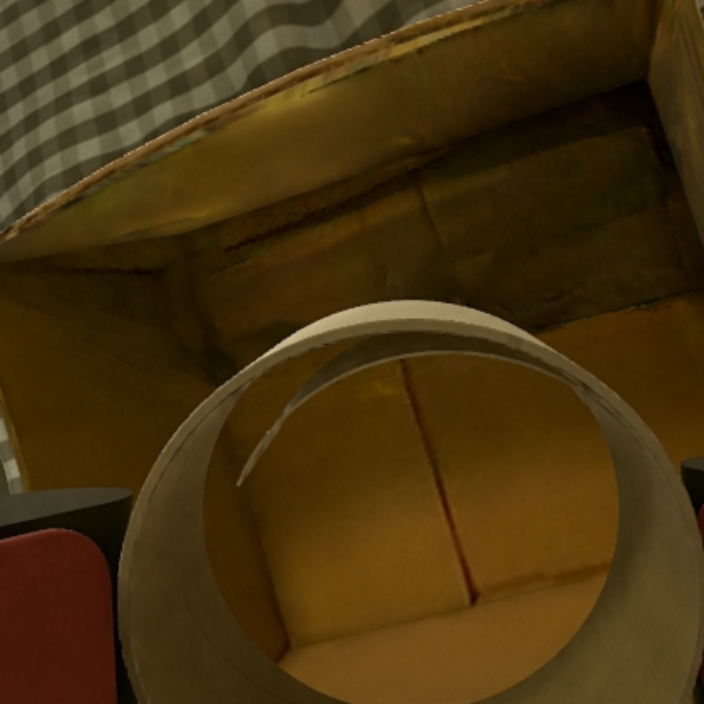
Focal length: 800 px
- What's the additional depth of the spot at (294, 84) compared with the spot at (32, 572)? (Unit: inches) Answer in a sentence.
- The gap is 4.1 inches.
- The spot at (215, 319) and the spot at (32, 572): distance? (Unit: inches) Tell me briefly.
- Just about 9.4 inches.
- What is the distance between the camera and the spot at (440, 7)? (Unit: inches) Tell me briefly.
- Around 11.0 inches.
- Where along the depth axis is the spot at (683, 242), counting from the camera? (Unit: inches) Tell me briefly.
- Estimated at 10.8 inches.
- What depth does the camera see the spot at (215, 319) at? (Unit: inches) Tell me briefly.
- Around 13.2 inches.
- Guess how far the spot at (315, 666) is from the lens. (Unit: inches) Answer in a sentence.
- I'd estimate 11.9 inches.
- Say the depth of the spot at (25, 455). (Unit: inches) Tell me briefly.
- Around 9.8 inches.
